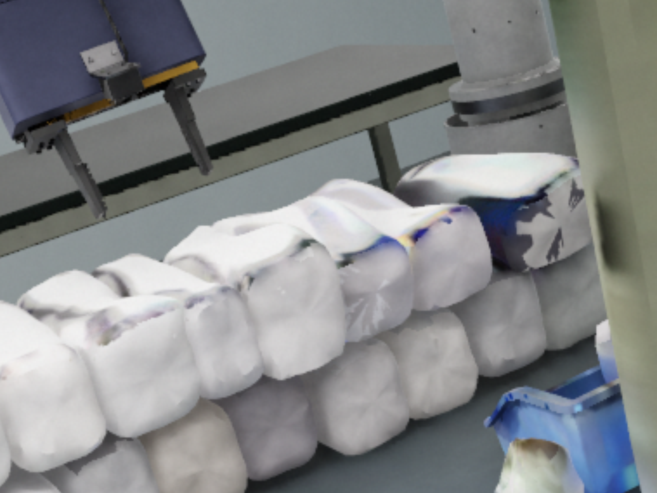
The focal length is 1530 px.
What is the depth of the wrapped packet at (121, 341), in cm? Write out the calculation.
Real size ≈ 7.1 cm
Edges: (86, 367), (179, 300)
Size in pixels = √((179 − 86)² + (367 − 300)²) = 115 px
Distance from the camera = focal length × real size ÷ size in pixels = 1530 × 7.1 ÷ 115 = 94.5 cm
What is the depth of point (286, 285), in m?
0.96
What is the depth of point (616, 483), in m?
0.86
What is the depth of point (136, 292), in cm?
103.2
